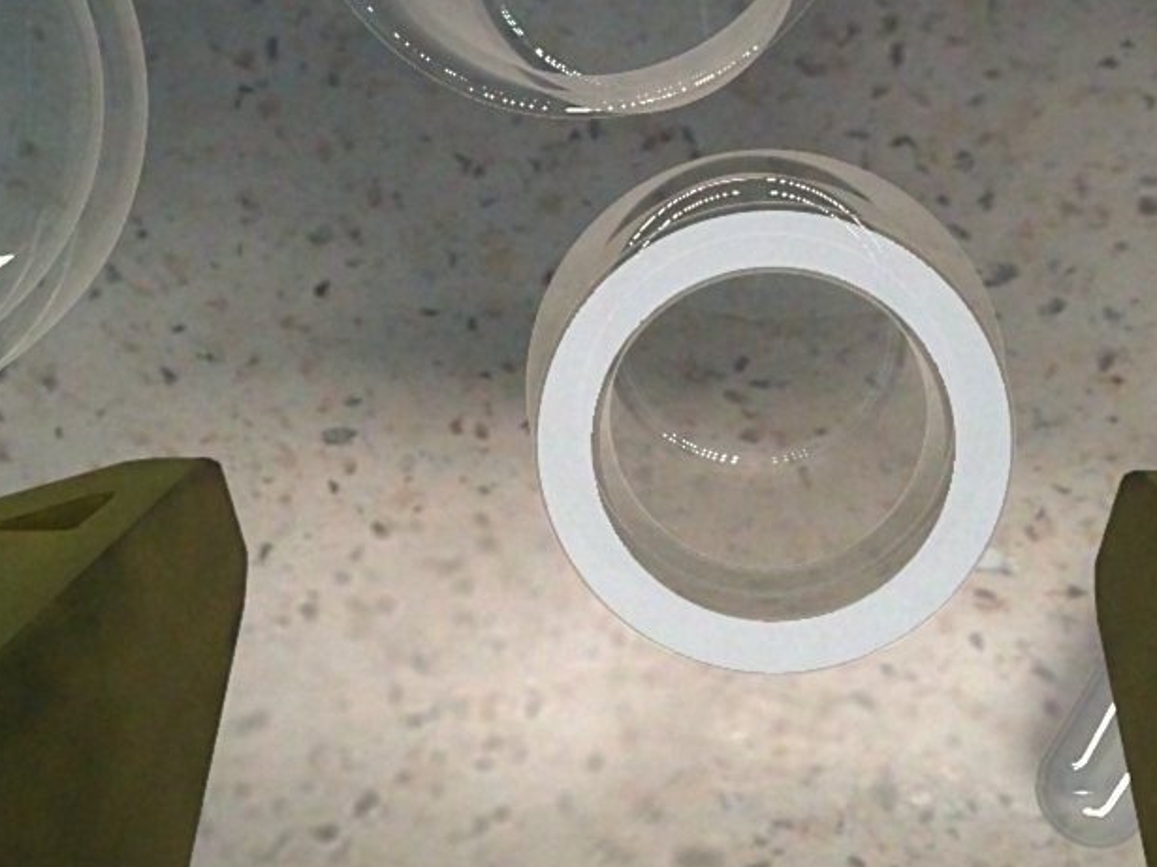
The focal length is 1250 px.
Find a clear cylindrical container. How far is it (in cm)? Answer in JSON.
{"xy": [734, 301], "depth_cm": 16.0}
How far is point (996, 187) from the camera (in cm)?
16.1
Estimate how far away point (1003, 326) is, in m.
0.164
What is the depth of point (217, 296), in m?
0.169
